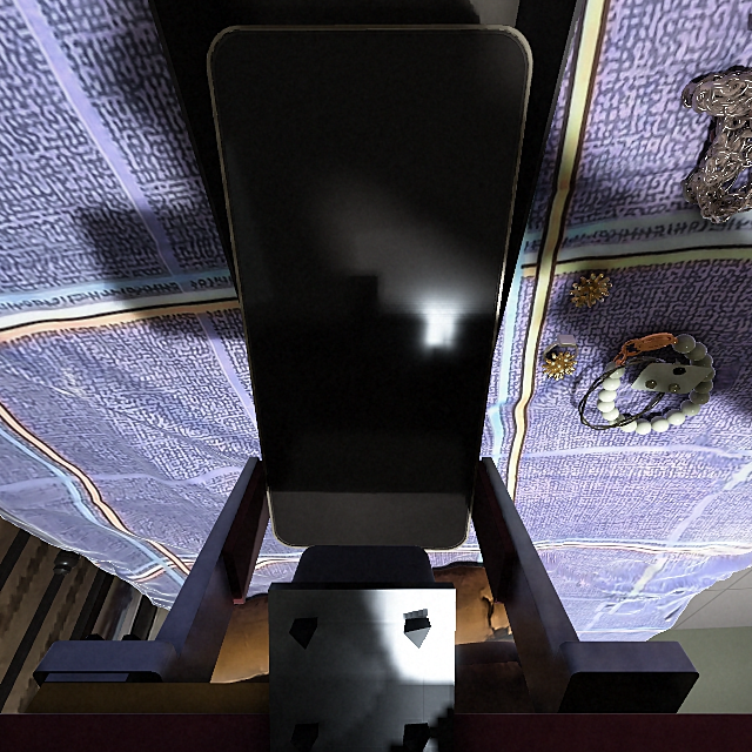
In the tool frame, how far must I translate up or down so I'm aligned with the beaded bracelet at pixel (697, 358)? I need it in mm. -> Up by 21 millimeters.
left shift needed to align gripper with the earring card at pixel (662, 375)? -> Nope.
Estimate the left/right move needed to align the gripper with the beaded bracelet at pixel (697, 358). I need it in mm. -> Right by 165 millimeters.
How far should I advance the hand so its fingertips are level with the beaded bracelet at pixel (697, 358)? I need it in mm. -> Roughly 69 millimeters.
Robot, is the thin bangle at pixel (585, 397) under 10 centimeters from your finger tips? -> Nope.
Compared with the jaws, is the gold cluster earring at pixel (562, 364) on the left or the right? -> Right.
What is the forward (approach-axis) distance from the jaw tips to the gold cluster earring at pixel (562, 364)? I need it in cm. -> Roughly 7.6 centimeters.
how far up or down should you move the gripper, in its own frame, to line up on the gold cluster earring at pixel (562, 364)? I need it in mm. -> Up by 14 millimeters.
